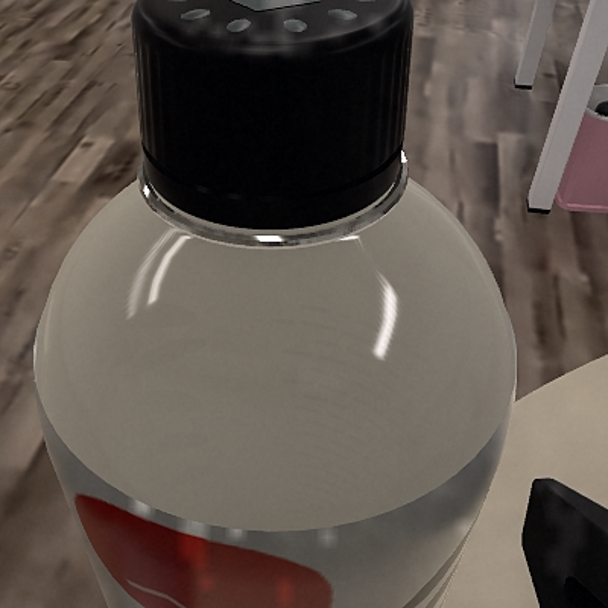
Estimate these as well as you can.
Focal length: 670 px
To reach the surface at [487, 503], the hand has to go right.
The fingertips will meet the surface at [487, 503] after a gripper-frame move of 9.7 centimetres to the right, 11.5 centimetres down and 12.7 centimetres forward.
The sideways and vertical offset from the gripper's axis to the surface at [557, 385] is 14.7 centimetres to the right and 9.7 centimetres down.
